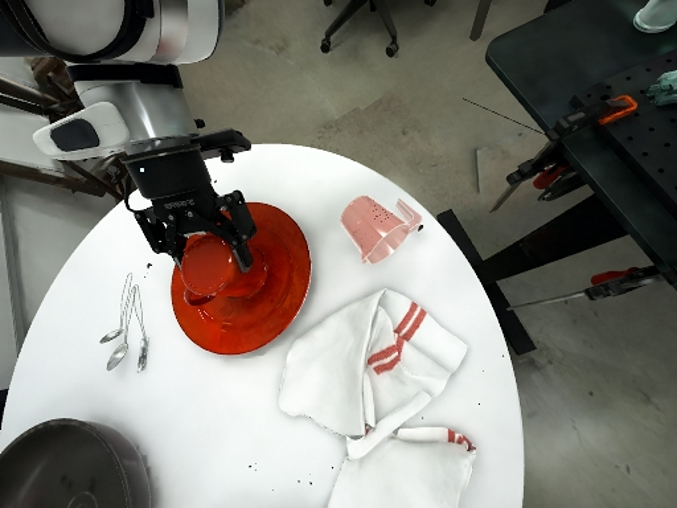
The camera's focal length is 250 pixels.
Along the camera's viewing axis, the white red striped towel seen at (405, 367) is 32.1 cm out.
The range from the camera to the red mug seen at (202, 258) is 32.2 cm.
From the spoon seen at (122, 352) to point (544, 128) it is 78.4 cm.
